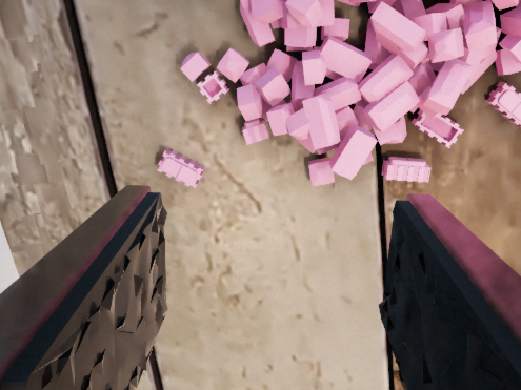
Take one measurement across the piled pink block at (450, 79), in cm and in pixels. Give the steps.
Real span ≈ 1.7 cm
Opposite edges: (434, 110), (461, 59)
Span in the image = sqrt((461 - 434)^2 + (110 - 59)^2) = 58 px
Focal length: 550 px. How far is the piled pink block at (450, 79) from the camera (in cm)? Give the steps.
Depth = focal length * real span / span in the image = 550 * 1.7 / 58 = 16.1 cm
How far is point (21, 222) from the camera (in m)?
0.207
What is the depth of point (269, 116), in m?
0.171
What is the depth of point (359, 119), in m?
0.181
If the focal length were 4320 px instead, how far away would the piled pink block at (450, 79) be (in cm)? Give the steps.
Depth = focal length * real span / span in the image = 4320 * 1.7 / 58 = 126.6 cm
